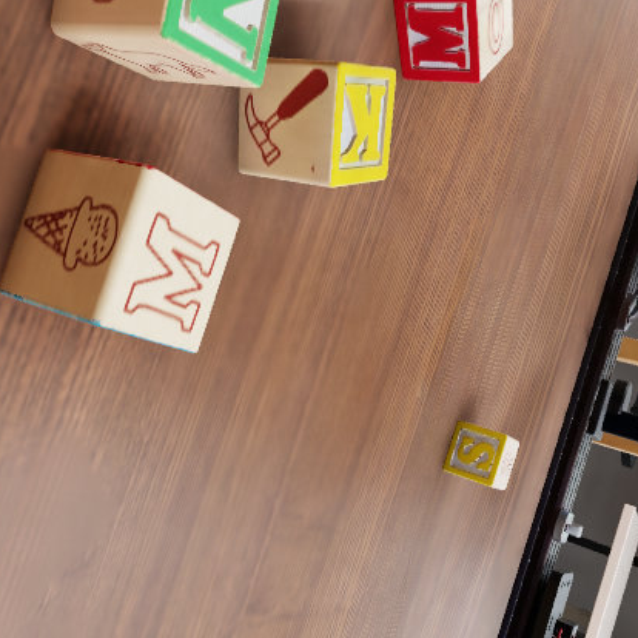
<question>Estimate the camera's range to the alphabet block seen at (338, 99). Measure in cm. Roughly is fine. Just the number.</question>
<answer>17</answer>
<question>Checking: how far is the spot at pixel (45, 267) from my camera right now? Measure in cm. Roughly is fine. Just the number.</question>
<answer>14</answer>
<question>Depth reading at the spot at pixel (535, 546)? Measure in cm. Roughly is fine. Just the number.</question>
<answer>64</answer>
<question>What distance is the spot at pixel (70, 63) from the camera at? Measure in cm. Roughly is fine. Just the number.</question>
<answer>15</answer>
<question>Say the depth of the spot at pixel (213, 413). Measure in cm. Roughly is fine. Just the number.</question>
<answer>21</answer>
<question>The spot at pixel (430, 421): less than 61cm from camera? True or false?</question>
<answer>True.</answer>
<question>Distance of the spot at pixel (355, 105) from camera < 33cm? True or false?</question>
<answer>True.</answer>
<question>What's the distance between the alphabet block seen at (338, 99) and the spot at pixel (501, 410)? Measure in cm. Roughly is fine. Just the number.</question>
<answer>34</answer>
